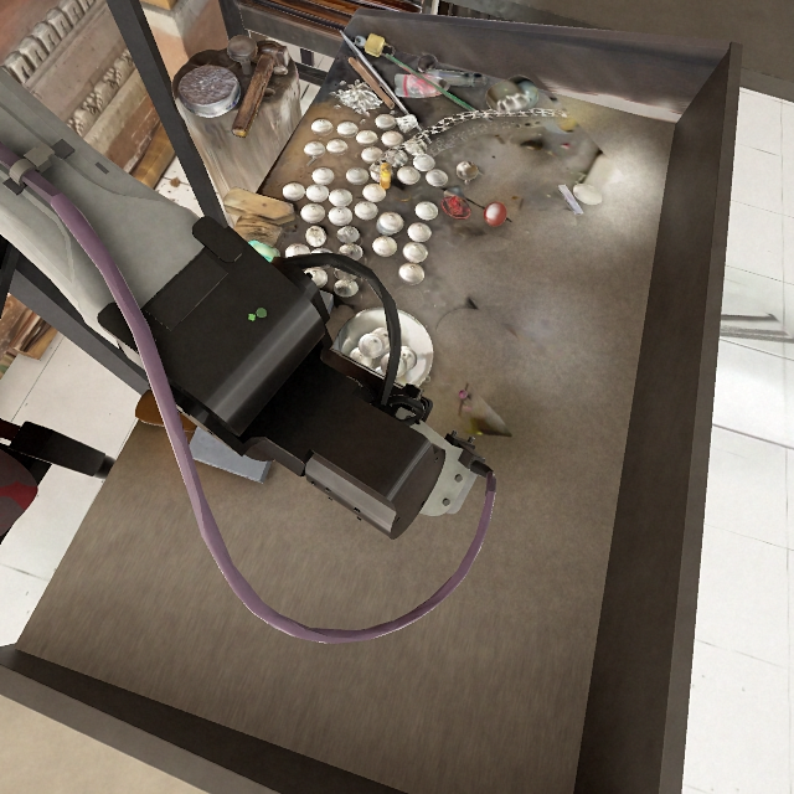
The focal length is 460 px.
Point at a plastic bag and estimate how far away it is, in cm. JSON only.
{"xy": [413, 89], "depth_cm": 64.3}
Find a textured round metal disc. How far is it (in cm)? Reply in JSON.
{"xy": [212, 81], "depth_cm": 83.8}
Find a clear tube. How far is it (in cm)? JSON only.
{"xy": [480, 78], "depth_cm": 65.0}
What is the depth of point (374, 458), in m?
0.223
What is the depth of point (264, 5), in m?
1.262
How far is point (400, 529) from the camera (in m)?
0.255
